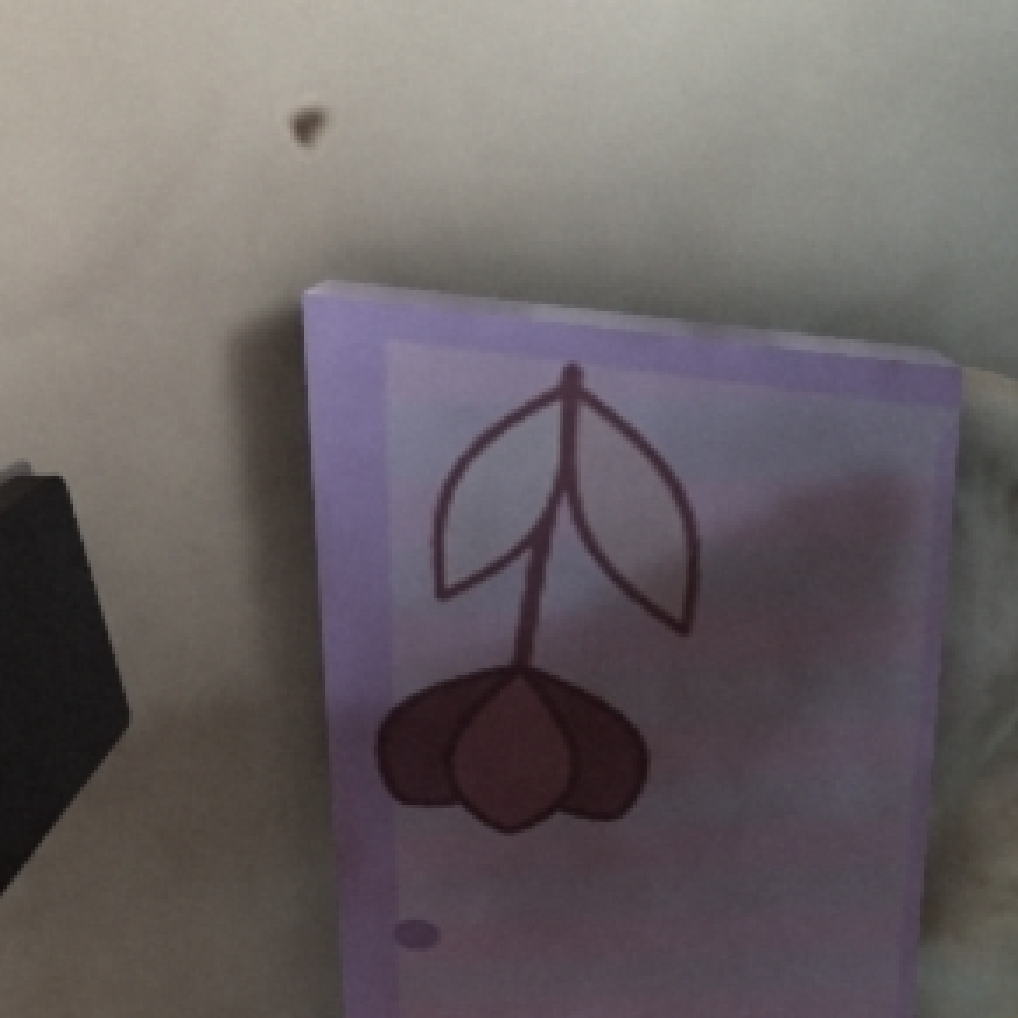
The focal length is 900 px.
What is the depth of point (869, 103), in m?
0.09
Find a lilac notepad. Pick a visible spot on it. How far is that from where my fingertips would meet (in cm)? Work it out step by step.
Where the fingertips would meet: pixel (591, 595), depth ≈ 7.4 cm
Lilac notepad: pixel (589, 830), depth ≈ 10.9 cm
Forward = object depth − fingertip depth = 10.9 − 7.4 = 3.5 cm
Right of the fingertips ≈ -0.2 cm
Down from the fingertips ≈ 3.0 cm
Total distance = √(forward² + right² + down²) = √(3.5² + (-0.2)² + 3.0²) = 4.6 cm
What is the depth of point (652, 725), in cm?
10.3
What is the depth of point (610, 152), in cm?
9.2
